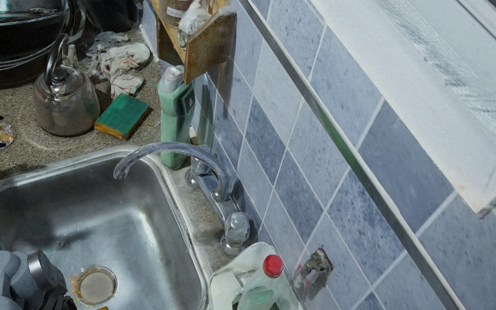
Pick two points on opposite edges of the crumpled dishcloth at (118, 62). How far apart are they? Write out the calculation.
Physical size ≈ 12.8 cm
Opposite edges: (102, 73), (146, 46)
Size in pixels = √((146 − 102)² + (73 − 46)²) = 52 px
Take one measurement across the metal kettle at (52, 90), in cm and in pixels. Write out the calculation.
Physical size ≈ 11.9 cm
Opposite edges: (32, 100), (86, 76)
Size in pixels = √((86 − 32)² + (100 − 76)²) = 59 px
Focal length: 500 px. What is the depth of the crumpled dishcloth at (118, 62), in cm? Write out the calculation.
Depth = focal length × physical size / size in pixels = 500 × 12.8 / 52 = 123.1 cm
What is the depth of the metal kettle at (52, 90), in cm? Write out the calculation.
Depth = focal length × physical size / size in pixels = 500 × 11.9 / 59 = 100.8 cm
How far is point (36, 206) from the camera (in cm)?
106.6
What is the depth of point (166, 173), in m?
1.053
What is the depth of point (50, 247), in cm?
109.8
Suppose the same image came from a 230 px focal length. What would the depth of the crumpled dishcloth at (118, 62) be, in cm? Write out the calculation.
Depth = focal length × physical size / size in pixels = 230 × 12.8 / 52 = 56.6 cm
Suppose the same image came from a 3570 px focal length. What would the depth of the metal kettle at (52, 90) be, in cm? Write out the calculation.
Depth = focal length × physical size / size in pixels = 3570 × 11.9 / 59 = 720.1 cm
